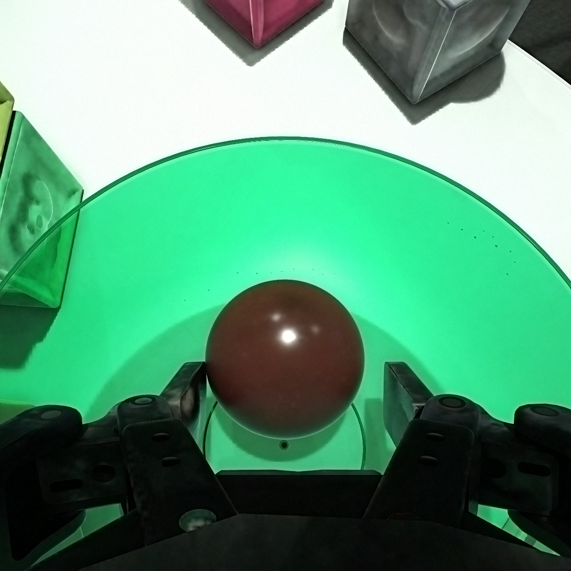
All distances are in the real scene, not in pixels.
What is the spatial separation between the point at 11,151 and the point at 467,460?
15.7cm

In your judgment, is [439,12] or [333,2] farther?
[333,2]

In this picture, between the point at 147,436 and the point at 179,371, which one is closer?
the point at 147,436

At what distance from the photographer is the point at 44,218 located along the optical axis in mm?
179

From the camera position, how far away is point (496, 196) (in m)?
0.210

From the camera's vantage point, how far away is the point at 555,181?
0.212m

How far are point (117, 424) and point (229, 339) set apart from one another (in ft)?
0.139

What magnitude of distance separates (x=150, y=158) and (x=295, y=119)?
0.222 ft

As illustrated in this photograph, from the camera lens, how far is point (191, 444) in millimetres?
80

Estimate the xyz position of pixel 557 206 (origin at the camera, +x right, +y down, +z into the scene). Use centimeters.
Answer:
(11.8, -3.4, 20.9)

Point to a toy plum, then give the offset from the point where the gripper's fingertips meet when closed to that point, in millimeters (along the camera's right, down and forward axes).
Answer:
[278,373], offset (-4, -8, -25)

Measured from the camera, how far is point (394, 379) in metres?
0.142

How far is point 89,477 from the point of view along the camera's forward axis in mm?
104

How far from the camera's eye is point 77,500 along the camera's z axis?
10.4 cm

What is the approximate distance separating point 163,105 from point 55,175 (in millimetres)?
62

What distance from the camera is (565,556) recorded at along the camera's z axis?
96 mm

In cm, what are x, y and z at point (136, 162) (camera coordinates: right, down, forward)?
(-6.6, -5.4, 21.2)

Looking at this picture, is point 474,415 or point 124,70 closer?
point 474,415
